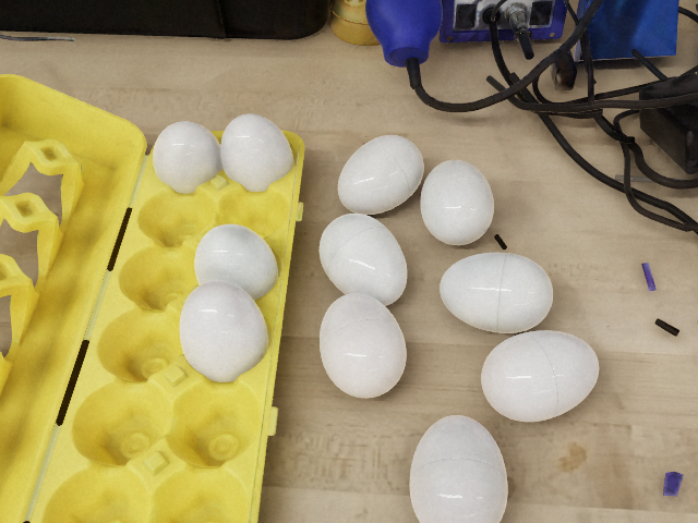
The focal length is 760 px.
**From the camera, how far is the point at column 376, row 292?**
425 mm

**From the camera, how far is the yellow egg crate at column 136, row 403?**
398 mm

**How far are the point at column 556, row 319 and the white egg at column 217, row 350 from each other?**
196 mm

